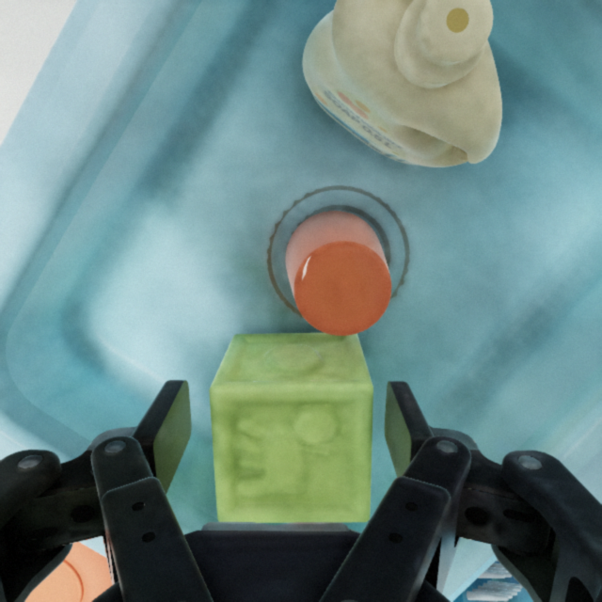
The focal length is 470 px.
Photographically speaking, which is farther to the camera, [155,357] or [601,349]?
[155,357]

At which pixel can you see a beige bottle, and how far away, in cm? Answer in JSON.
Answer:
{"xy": [394, 90], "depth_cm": 10.8}

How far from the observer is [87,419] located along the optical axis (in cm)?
17.4

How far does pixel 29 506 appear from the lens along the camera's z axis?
0.11 metres

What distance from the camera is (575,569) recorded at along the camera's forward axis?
0.292 feet

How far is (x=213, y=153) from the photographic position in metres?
0.18

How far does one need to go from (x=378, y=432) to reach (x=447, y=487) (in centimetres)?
11.6

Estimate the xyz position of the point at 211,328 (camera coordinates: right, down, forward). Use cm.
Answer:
(-3.9, 1.2, 20.3)

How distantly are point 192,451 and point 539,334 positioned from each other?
152 mm

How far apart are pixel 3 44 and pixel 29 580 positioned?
0.22 meters

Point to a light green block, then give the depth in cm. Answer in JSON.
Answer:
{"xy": [273, 389], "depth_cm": 15.3}

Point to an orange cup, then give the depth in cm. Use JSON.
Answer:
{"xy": [337, 293], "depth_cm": 14.7}

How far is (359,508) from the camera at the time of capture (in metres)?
0.16

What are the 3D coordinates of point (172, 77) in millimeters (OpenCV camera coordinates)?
(-40, -69, 145)

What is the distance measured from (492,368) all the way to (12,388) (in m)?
0.19

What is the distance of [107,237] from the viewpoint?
0.18 m

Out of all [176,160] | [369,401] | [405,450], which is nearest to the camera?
[405,450]

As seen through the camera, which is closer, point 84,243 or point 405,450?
point 405,450

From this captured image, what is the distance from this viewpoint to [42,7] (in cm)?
20.5

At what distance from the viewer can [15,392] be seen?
0.524 feet
